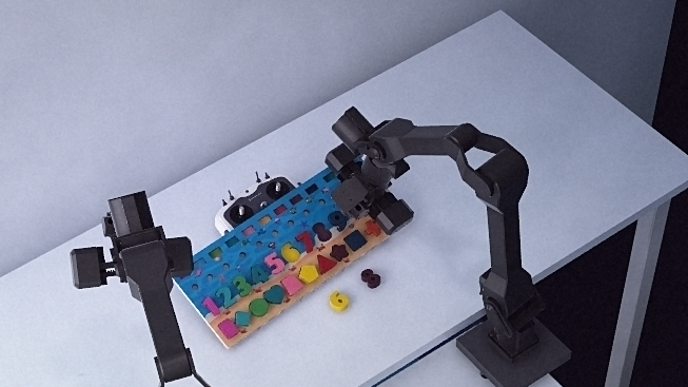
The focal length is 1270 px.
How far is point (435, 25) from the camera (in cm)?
272.3
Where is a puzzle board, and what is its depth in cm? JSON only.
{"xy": [281, 214], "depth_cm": 232.4}
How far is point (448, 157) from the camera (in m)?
2.474
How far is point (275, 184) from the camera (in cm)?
238.5
